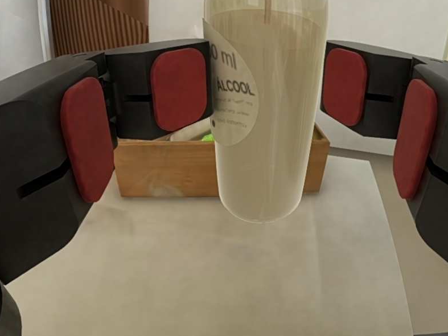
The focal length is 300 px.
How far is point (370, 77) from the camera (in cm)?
11.5
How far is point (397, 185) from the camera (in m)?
0.086
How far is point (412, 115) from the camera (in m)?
0.078
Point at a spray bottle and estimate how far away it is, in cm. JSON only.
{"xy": [275, 89], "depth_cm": 13.4}
